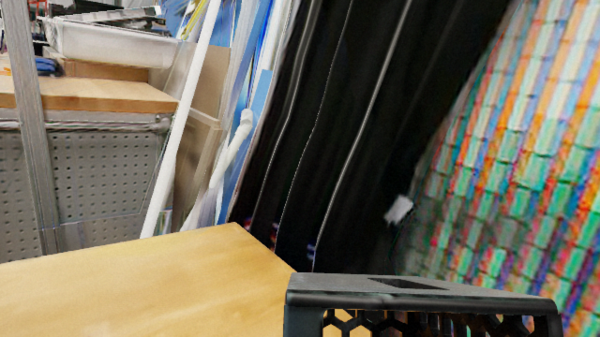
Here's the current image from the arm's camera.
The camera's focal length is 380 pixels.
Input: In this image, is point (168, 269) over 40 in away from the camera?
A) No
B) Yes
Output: A
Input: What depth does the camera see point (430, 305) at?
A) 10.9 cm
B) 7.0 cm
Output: A
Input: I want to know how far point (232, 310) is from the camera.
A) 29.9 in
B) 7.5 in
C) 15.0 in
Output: C
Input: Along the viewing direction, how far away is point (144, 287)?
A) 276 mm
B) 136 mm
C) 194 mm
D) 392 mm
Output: D
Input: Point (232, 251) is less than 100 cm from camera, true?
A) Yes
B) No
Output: A
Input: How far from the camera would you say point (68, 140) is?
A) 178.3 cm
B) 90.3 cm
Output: B
